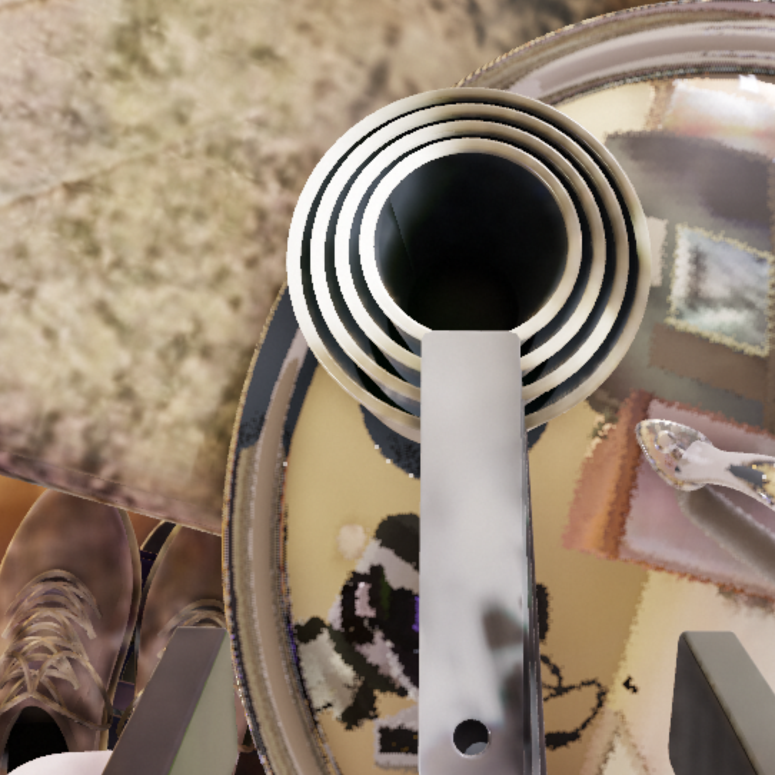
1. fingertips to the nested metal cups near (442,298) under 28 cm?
yes
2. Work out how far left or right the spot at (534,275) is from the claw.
2.1 cm right
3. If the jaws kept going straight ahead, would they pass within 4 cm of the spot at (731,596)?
no
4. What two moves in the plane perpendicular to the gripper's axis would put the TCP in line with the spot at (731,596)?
7.9 cm right; 4.2 cm down
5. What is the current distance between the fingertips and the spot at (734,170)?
20.3 cm
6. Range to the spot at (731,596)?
26.1 cm
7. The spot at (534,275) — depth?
22.4 cm
